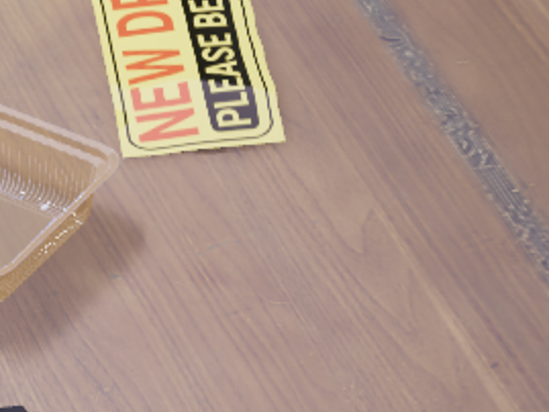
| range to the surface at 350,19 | 7.6 feet |
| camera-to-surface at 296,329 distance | 6.9 feet |
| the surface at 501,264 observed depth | 7.1 feet |
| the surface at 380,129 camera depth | 7.4 feet |
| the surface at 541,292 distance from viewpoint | 7.0 feet |
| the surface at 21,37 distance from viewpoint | 7.6 feet |
